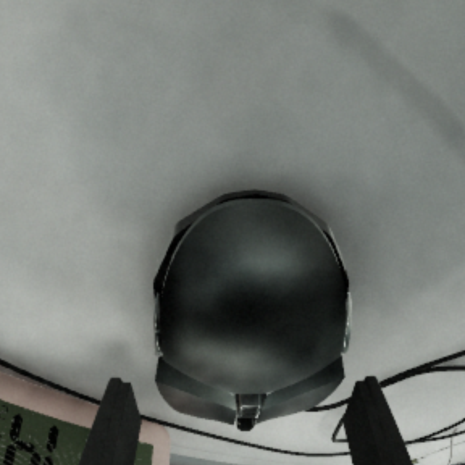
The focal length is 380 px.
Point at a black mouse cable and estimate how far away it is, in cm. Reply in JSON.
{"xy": [423, 367], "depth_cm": 17.2}
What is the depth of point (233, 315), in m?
0.094
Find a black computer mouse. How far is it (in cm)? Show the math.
Position in the image: (275, 323)
Edges: (153, 310), (351, 310)
Size in the image = 351 − 153 = 198 px
Actual size ≈ 5.3 cm
Distance = focal length × actual size / size in the image = 380 × 5.3 / 198 = 10.2 cm
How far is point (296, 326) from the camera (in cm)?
9.6
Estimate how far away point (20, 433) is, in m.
0.165
